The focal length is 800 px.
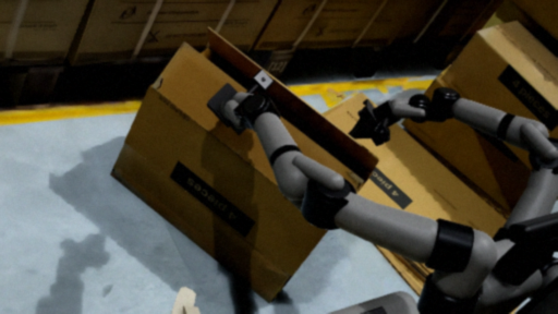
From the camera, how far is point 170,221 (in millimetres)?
2058

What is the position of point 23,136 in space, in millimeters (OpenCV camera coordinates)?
(-653, -52, 2043)

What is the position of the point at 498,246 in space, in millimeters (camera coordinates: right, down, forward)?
(418, 171, 1523)

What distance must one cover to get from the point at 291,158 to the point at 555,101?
1.264 meters

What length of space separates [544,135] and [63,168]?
45.93 inches

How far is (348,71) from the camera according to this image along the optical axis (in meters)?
2.919

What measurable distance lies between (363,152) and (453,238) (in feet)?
2.035

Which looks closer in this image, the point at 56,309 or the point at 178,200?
the point at 56,309

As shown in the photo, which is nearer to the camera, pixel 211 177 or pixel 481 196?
pixel 211 177

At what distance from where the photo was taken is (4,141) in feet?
6.584

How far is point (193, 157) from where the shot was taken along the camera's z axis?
1.918m

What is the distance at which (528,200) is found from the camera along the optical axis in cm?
171.7

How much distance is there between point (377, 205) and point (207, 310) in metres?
0.710

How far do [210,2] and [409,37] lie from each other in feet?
3.195

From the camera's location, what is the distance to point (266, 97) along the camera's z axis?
1.589m

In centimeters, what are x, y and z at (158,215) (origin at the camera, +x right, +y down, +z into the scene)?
(-31.1, 15.0, 206.3)

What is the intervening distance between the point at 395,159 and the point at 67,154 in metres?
1.070

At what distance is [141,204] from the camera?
6.765ft

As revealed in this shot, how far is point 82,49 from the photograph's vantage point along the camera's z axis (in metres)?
2.039

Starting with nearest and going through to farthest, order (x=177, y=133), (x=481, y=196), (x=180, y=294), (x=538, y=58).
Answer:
(x=180, y=294) < (x=177, y=133) < (x=538, y=58) < (x=481, y=196)

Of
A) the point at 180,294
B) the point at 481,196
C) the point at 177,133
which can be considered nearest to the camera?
the point at 180,294

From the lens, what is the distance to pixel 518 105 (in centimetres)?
246.0

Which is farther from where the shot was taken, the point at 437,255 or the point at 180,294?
the point at 437,255
